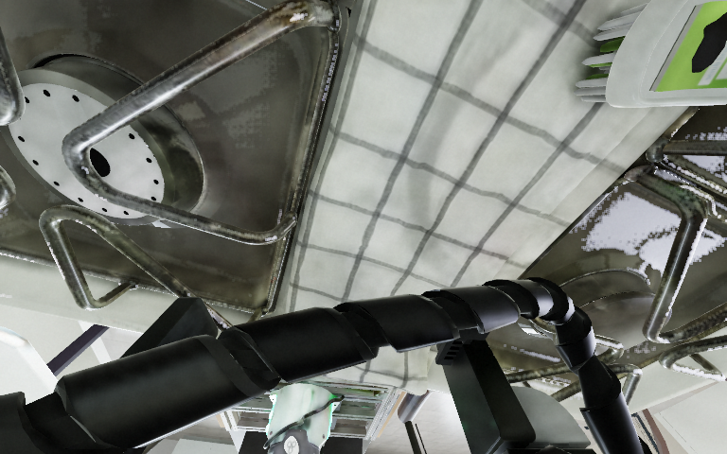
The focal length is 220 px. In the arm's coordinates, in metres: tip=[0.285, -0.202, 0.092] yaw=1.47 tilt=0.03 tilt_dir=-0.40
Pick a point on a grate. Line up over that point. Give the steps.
Grate: at (709, 322)
Spot straight below the gripper: (342, 223)
Gap right in the picture ~ 0.246 m
Gap up in the picture ~ -0.059 m
Picture right, in the arm's axes = (cos(yaw), sin(yaw)) = (cos(1.47), sin(1.47)) = (0.101, 0.995)
Picture up, in the arm's axes = (-sin(yaw), cos(yaw)) = (-0.995, 0.101)
Move = gap right * picture right + gap up * picture up = 0.246 * (0.101, 0.995) + (-0.059) * (-0.995, 0.101) = (0.084, 0.239) m
New position = tip + move = (0.285, -0.202) + (0.084, 0.239) = (0.369, 0.037) m
Length of the move = sqrt(0.084**2 + 0.239**2) = 0.253 m
Already lined up (within 0.02 m)? 0.253 >= 0.02, so no
